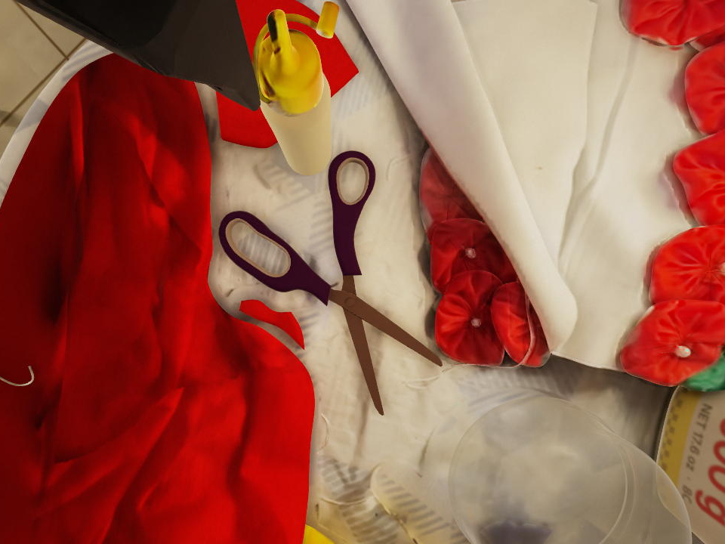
Operator: camera to the red fabric scrap at <286, 326> distance pls
Use centimeters. Return JSON.
Robot: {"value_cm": 24.7}
Operator: How far is the red fabric scrap at <286, 326> located from the purple handled scissors at <350, 265>? Use centimeters. Return JSON.
Robot: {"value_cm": 6.6}
Operator: How far back from the lens is the purple handled scissors at <350, 265>? Use centimeters. Return JSON.
Robot: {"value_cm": 24.8}
Operator: Guess how far pixel <569, 272> is from the lens. Use centimeters. Return JSON.
Robot: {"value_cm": 25.1}
Operator: Can you tell how far pixel <120, 137> is from the camera? Use centimeters. Return JSON.
Robot: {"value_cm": 22.5}
Operator: Does pixel <112, 185> sit beyond the 10 centimeters mark from the camera? Return JSON.
Robot: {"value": true}
